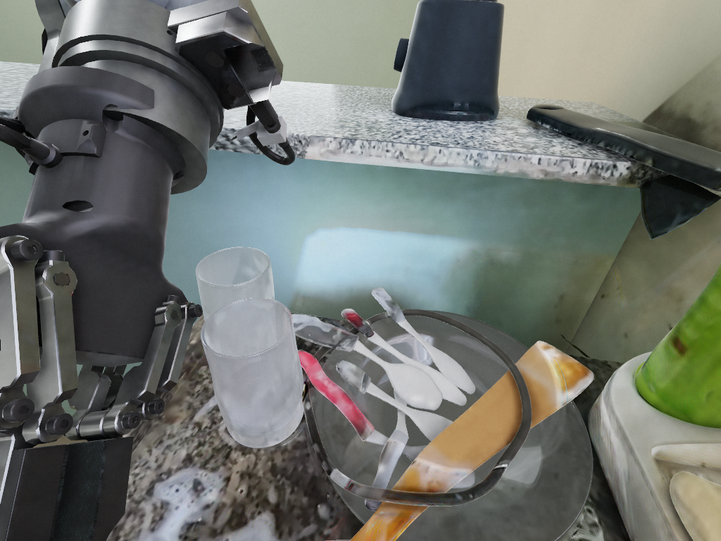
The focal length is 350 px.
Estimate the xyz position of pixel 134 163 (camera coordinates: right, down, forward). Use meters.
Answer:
(-0.095, -0.045, 0.147)

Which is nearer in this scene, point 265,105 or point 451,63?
point 265,105

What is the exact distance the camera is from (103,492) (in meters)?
0.122

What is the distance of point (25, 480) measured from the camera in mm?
101

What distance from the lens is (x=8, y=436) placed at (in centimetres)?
10.4

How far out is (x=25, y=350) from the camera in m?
0.099

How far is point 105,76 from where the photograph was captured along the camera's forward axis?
0.466 feet

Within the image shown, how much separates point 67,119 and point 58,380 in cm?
10.2

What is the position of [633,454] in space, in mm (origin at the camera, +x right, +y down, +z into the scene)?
(205, 138, 263)

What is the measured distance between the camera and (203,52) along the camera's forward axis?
16.0 centimetres

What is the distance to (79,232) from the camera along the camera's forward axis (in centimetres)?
12.7

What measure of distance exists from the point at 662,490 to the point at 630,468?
24 millimetres

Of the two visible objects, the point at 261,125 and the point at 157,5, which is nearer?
the point at 157,5

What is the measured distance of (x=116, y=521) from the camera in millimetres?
125

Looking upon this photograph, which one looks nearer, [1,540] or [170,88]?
[1,540]

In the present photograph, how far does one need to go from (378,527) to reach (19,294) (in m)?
0.232

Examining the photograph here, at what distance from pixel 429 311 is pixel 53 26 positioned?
0.363 meters
